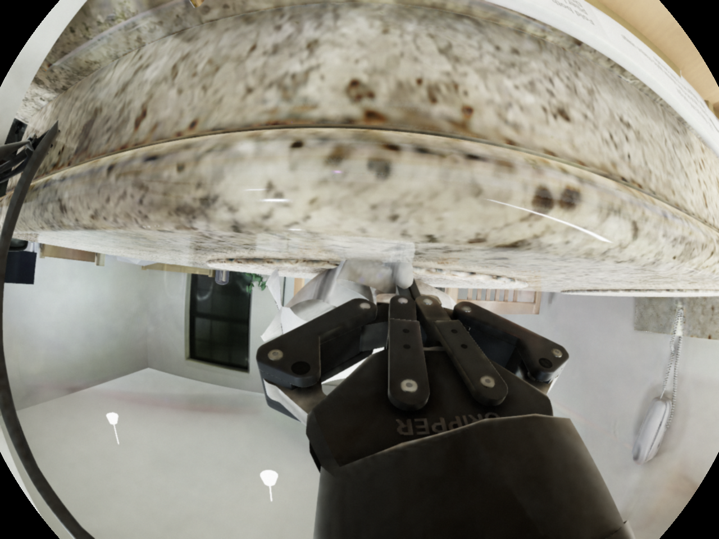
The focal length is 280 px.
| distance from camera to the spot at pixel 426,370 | 0.081 m. |
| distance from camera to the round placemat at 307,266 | 0.172 m. |
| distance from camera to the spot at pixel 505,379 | 0.084 m. |
